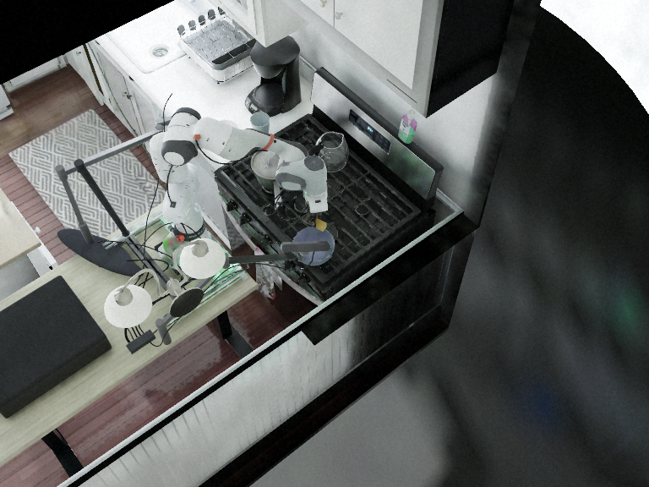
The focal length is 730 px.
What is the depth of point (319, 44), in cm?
331.7
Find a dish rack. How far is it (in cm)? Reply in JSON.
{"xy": [231, 59], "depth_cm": 344.4}
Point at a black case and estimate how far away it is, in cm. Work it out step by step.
Position in the image: (59, 320)
Edges: (7, 306), (59, 383)
Apparent size = √((59 - 7)² + (383 - 306)²) = 93 px
Physical size ≈ 37.1 cm
Depth = focal length · physical size / apparent size = 730 · 37.1 / 93 = 291.2 cm
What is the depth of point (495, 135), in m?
2.65
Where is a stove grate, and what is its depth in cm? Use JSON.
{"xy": [311, 268], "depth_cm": 293.1}
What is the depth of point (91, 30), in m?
1.21
